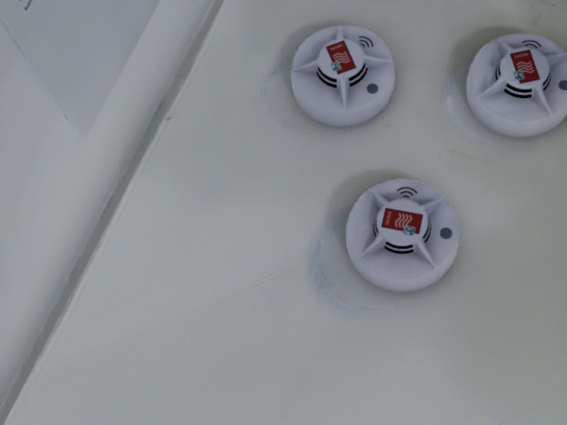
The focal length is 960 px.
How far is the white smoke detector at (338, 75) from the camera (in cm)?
87.7
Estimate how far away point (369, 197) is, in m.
0.828
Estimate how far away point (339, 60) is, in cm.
86.8
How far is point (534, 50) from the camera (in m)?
0.851
